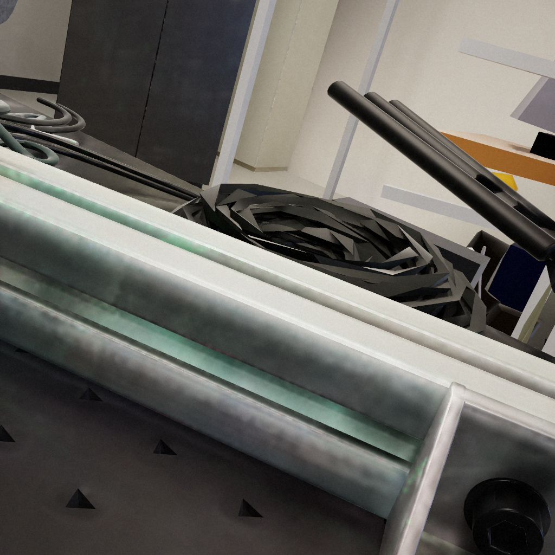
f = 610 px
Looking at this photo, what's the depth of the spot at pixel (282, 505) in centimetres?
13.9 centimeters

From the spot at pixel (400, 148), how far is the spot at pixel (29, 546) in centimetres?
30.0 centimeters

ok so the spot at pixel (50, 103) and the spot at pixel (32, 452), which one is further away from the camera in this shot
the spot at pixel (50, 103)

How much larger is the depth of the spot at pixel (400, 148) than that of the spot at pixel (29, 546) in centimetres?
24.6 centimeters

